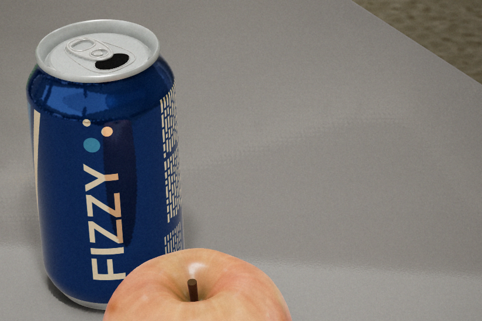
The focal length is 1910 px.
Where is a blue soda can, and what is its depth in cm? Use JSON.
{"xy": [84, 133], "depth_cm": 81.4}
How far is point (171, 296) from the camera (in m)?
0.76
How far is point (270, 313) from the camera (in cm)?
76.2
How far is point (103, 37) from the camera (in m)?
0.84
